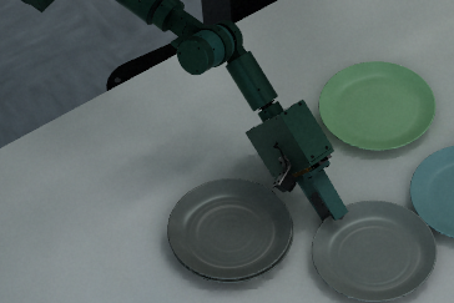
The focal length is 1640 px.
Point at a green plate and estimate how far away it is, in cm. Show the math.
Position in the image: (407, 104)
Edges: (318, 105), (436, 105)
Size in pixels = 436 − 318 = 118 px
Physical size ≈ 18.5 cm
Distance = focal length × physical size / size in pixels = 1640 × 18.5 / 118 = 257.1 cm
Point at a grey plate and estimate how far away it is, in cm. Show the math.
Position in the image: (372, 254)
Edges: (312, 251), (436, 251)
Size in pixels = 436 − 312 = 124 px
Physical size ≈ 18.1 cm
Distance = focal length × physical size / size in pixels = 1640 × 18.1 / 124 = 239.4 cm
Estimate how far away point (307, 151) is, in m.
2.331
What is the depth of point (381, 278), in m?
2.372
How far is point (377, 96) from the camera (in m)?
2.580
